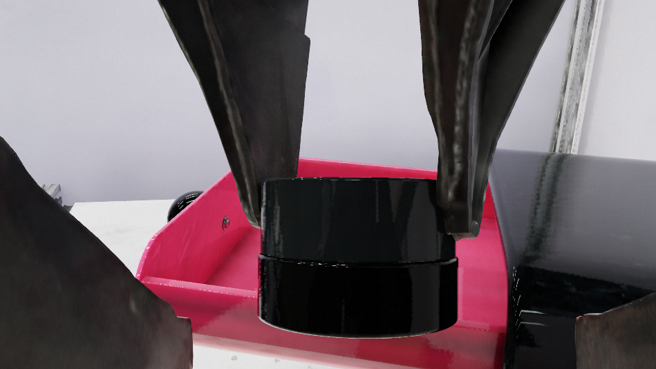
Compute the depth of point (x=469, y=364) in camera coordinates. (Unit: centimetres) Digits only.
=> 19.8
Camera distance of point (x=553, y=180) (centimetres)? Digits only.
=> 27.8
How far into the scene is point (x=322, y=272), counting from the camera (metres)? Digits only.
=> 0.114
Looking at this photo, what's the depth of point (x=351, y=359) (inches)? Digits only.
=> 8.2
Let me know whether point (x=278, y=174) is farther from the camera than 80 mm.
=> Yes.
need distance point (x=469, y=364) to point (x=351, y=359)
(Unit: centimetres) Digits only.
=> 4.1
